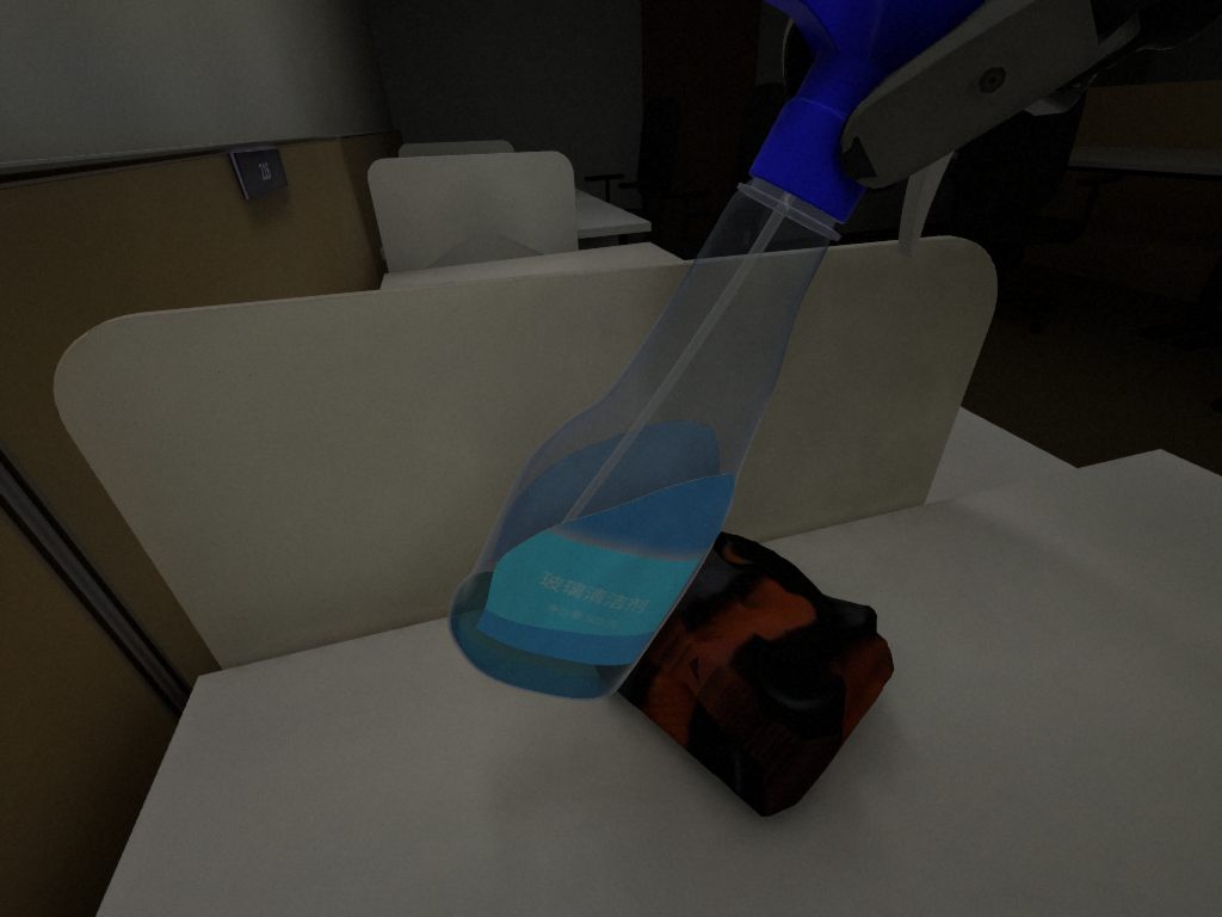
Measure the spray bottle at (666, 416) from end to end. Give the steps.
True size: about 20.7 cm
Edge pixels: (515, 688), (790, 194)
Apparent size = sqrt((790 - 515)^2 + (688 - 194)^2) = 565 px
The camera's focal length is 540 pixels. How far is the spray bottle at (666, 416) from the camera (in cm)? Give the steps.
Distance = focal length * true size / apparent size = 540 * 20.7 / 565 = 19.8 cm
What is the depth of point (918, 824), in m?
0.25
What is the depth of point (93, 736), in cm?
29.2
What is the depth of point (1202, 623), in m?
0.34
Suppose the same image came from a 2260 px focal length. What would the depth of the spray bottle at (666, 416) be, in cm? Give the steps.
Distance = focal length * true size / apparent size = 2260 * 20.7 / 565 = 82.8 cm
